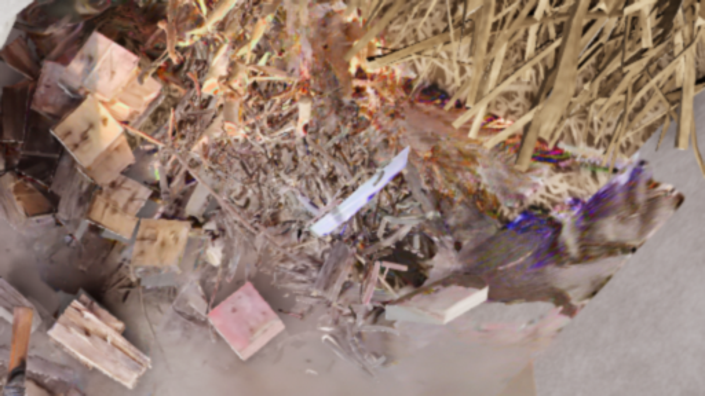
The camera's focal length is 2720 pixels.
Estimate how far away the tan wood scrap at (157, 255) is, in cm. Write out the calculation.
Real size ≈ 10.0 cm
Edges: (152, 276), (166, 220)
Size in the image = √((166 - 152)² + (276 - 220)²) = 58 px
Distance from the camera = focal length × real size / size in the image = 2720 × 10.0 / 58 = 469.0 cm
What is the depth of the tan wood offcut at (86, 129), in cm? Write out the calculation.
Real size ≈ 9.1 cm
Edges: (67, 149), (107, 110)
Size in the image = √((107 - 67)² + (149 - 110)²) = 56 px
Distance from the camera = focal length × real size / size in the image = 2720 × 9.1 / 56 = 442.0 cm
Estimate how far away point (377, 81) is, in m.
4.449
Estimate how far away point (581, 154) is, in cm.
452.8
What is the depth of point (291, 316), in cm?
446.9
